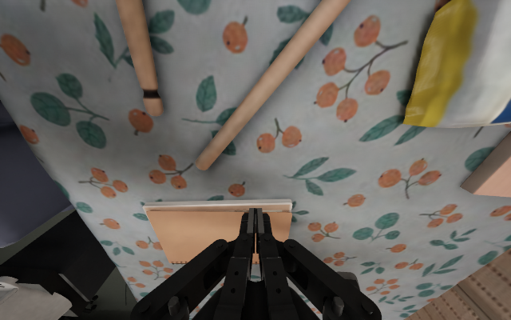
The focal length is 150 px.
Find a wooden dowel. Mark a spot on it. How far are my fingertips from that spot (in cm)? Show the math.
Where the fingertips would meet: at (255, 220), depth ≈ 15.7 cm
Wooden dowel: at (238, 118), depth ≈ 14.4 cm
Ahead = object depth - fingertip depth = 14.4 - 15.7 = -1.3 cm
Right of the fingertips ≈ -1.6 cm
Down from the fingertips ≈ -10.1 cm
Straight-line distance = sqrt(ahead^2 + right^2 + down^2) = sqrt((-1.3)^2 + (-1.6)^2 + (-10.1)^2) = 10.3 cm
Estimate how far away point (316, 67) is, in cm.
13.7
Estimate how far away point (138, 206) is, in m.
0.225
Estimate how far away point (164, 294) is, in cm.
8.2
